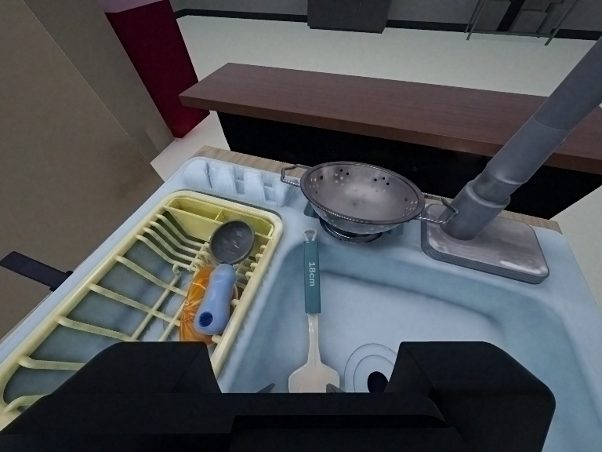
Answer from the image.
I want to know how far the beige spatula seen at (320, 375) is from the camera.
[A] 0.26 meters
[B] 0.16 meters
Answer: B
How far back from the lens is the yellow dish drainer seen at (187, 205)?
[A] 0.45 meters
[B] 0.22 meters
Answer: B
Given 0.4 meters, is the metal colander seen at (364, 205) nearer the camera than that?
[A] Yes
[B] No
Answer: A
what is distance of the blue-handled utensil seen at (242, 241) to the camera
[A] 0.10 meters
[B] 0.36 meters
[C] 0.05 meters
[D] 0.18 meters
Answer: D
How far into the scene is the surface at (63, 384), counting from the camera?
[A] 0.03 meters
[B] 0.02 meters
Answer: A
